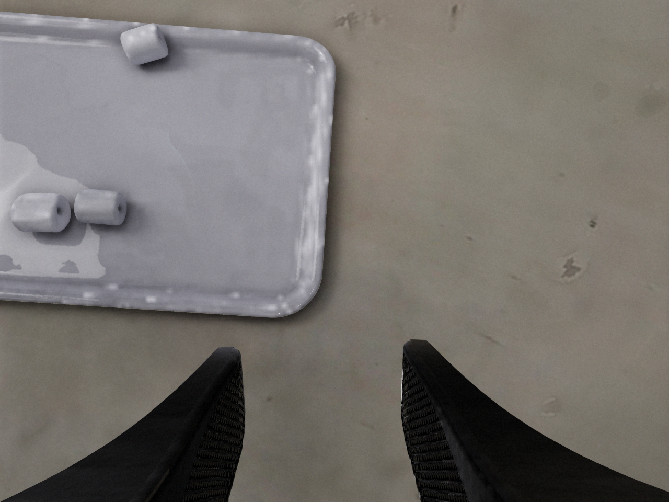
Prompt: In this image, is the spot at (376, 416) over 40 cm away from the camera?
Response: No

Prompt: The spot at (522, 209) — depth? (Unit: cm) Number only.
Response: 30.8

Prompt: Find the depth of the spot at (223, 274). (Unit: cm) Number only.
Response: 28.1

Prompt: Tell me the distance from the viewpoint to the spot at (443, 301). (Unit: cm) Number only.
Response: 28.7

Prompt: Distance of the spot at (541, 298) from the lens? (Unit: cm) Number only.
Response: 29.0

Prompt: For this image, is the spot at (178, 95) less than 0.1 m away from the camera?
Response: No

